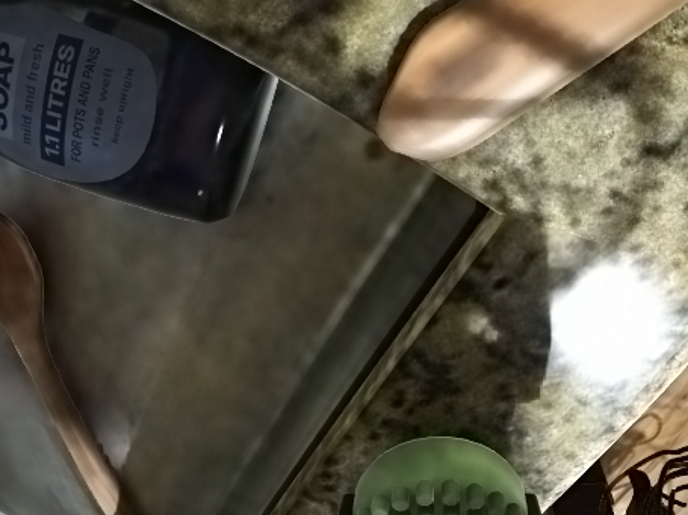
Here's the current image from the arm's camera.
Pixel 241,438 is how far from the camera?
16.3 in.
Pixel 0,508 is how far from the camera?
19.5 in.
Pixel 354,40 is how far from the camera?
6.4 in.
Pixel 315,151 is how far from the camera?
13.2 in.
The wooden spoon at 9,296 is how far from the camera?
15.1 in.
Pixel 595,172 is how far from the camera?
6.5 in.
